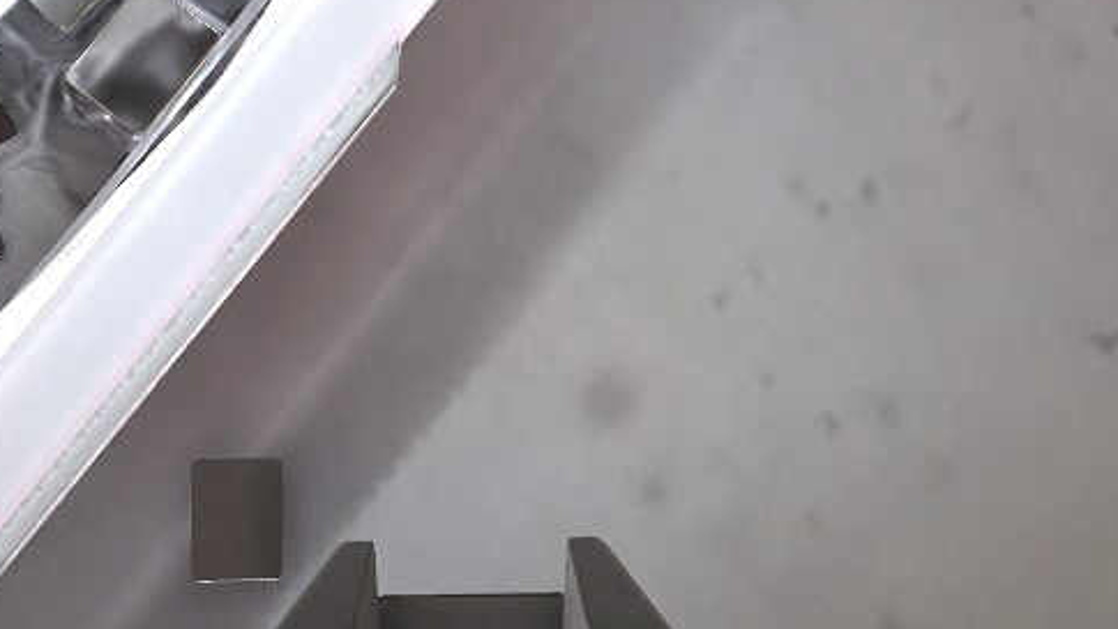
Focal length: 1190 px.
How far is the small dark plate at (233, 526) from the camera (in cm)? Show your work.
Real size ≈ 1.9 cm
Edge pixels: (237, 456), (237, 580)
Size in pixels = 580 - 456 = 124 px
Depth = focal length · real size / size in pixels = 1190 · 1.9 / 124 = 18.2 cm
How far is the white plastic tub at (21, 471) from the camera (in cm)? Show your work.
Real size ≈ 1.4 cm
Edge pixels: (140, 189), (248, 271)
Size in pixels = √((248 - 140)² + (271 - 189)²) = 136 px
Depth = focal length · real size / size in pixels = 1190 · 1.4 / 136 = 12.2 cm
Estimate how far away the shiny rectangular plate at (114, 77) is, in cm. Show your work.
Real size ≈ 1.8 cm
Edge pixels: (103, 108), (184, 6)
Size in pixels = √((184 - 103)² + (108 - 6)²) = 130 px
Depth = focal length · real size / size in pixels = 1190 · 1.8 / 130 = 16.5 cm
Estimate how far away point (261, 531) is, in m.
0.181
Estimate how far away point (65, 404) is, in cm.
12.1
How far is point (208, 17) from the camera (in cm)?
17.3
